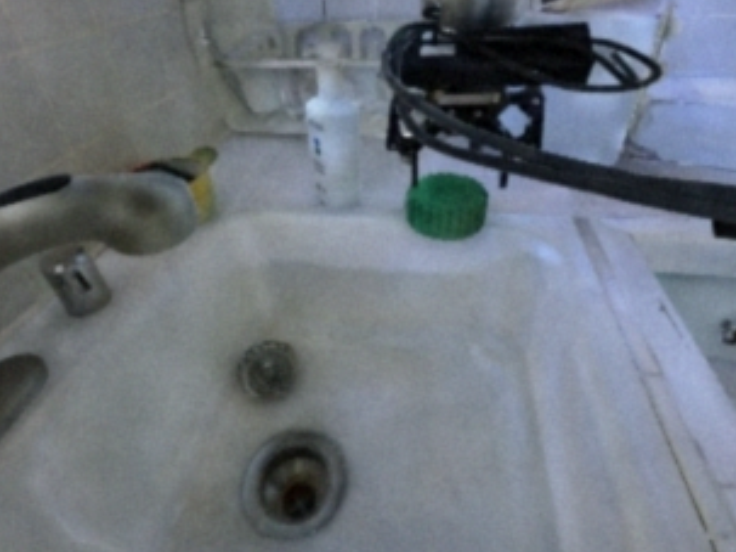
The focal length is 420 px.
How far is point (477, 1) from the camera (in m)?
0.314
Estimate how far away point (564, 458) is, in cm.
37.6
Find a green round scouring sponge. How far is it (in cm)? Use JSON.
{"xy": [440, 200], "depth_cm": 48.8}
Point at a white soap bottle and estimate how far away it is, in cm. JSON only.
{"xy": [338, 183], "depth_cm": 54.1}
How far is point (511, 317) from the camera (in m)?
0.552
